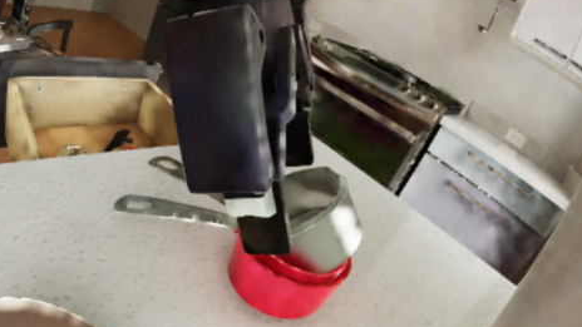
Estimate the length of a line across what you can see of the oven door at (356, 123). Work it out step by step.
True size ≈ 28.8 cm
Edge pixels: (341, 151), (371, 97)
Size in the image = √((371 − 341)² + (151 − 97)²) = 62 px
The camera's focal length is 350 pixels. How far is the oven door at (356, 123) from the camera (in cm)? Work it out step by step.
Depth = focal length × true size / size in the image = 350 × 28.8 / 62 = 162.6 cm
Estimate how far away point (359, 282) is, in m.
0.252
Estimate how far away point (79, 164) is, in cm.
23.1
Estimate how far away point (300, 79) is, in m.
0.196
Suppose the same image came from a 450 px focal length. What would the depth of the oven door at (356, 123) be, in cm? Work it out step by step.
Depth = focal length × true size / size in the image = 450 × 28.8 / 62 = 209.0 cm
